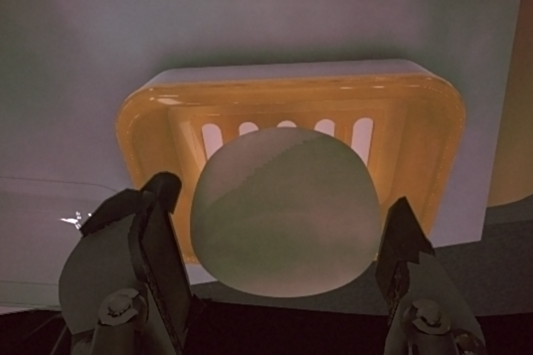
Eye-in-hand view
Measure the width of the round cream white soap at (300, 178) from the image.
The real width of the round cream white soap at (300, 178) is roughly 5.9 centimetres.
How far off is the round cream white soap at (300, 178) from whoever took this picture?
From the look of it, the round cream white soap at (300, 178) is 9.5 centimetres from the camera.
